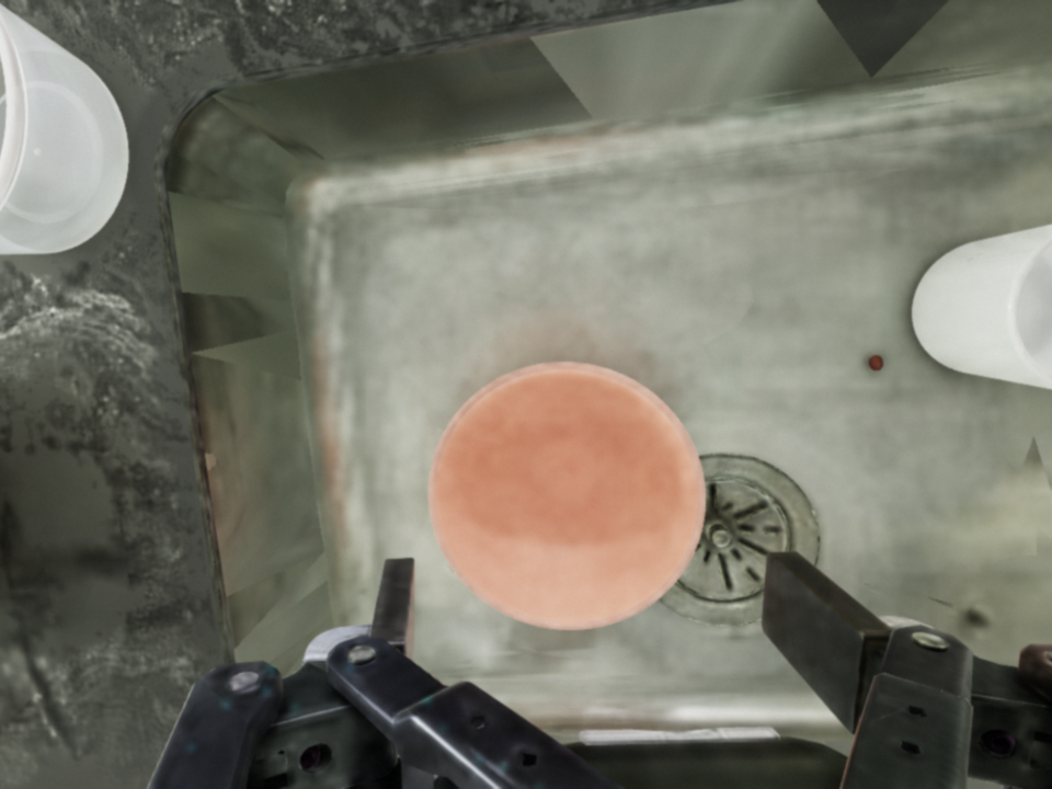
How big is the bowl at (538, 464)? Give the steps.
Physical size ≈ 14.9 cm
Edge pixels: (428, 495), (705, 495)
Size in the image = 705 − 428 = 277 px
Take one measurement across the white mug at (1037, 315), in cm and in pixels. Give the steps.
Physical size ≈ 7.3 cm
Edge pixels: (1037, 227), (1037, 386)
Size in the image = 386 − 227 = 159 px
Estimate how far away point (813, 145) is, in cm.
37.0
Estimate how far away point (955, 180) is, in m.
0.36
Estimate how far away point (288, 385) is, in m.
0.39
